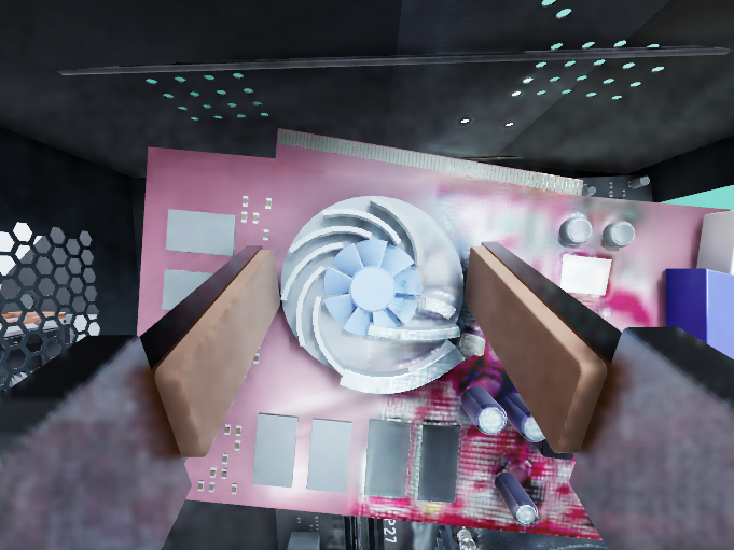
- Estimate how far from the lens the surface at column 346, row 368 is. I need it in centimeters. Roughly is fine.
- 8 cm
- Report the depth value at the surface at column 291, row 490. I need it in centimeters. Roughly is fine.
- 9 cm
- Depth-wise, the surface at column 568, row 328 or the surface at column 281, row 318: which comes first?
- the surface at column 568, row 328
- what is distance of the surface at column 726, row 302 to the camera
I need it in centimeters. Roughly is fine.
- 8 cm
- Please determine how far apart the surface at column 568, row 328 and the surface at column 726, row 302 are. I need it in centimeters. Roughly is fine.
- 7 cm
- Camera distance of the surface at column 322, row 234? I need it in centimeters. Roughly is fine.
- 8 cm
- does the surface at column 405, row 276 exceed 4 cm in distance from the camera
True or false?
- true
